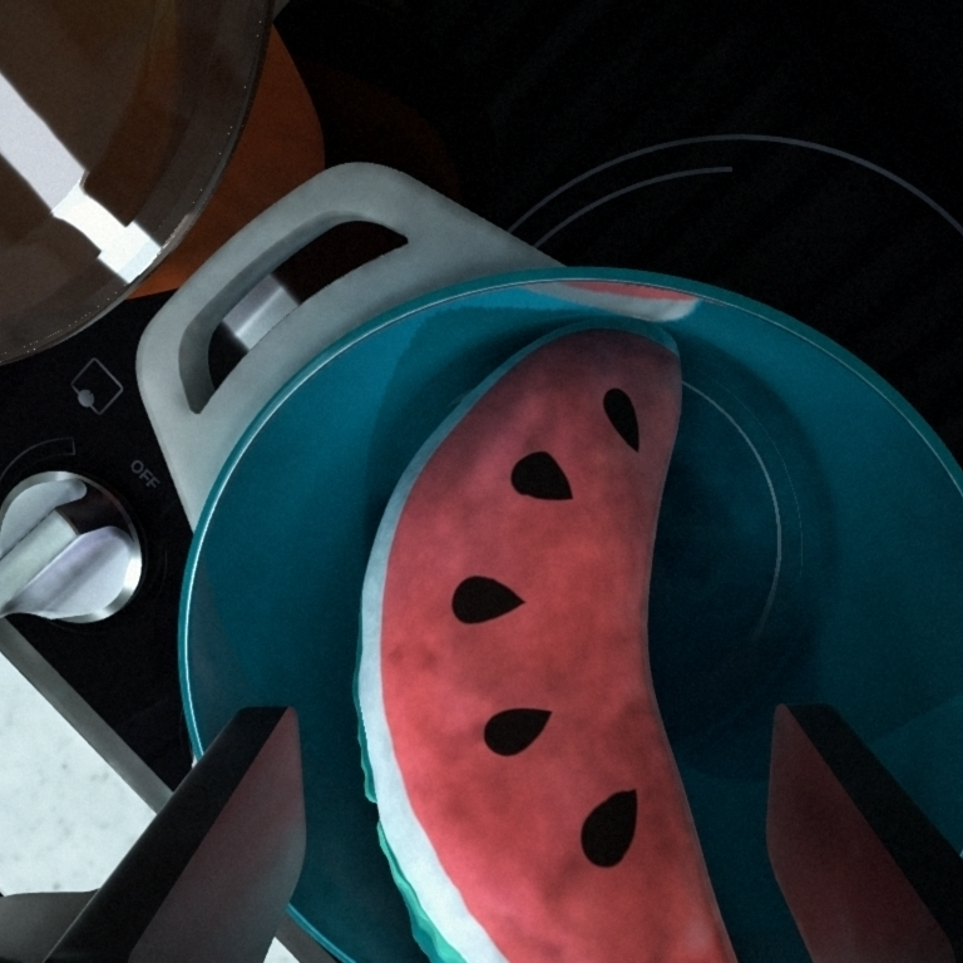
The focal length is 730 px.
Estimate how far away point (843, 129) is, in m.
0.15
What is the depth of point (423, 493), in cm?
12.4
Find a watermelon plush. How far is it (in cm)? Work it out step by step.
Location: (478, 546)
Edge pixels: (354, 669), (648, 642)
Size in the image = √((648 - 354)² + (669 - 642)²) = 295 px
True size ≈ 4.7 cm
Depth = focal length × true size / size in the image = 730 × 4.7 / 295 = 11.6 cm
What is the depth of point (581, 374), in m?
0.13
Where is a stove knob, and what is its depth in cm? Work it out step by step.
Location: (95, 559)
Edge pixels: (50, 471), (54, 618)
Size in the image = √((54 - 50)² + (618 - 471)²) = 147 px
True size ≈ 3.9 cm
Depth = focal length × true size / size in the image = 730 × 3.9 / 147 = 19.4 cm
